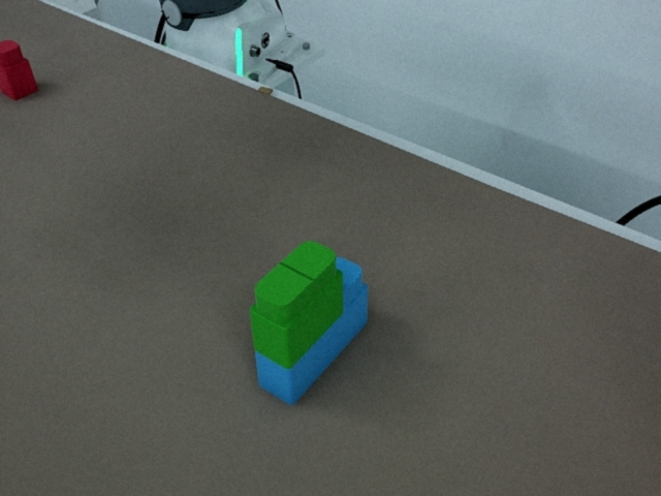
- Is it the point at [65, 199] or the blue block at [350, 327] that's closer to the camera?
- The blue block at [350, 327]
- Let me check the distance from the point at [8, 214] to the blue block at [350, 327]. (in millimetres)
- 339mm
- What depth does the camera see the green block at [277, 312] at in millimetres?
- 407mm
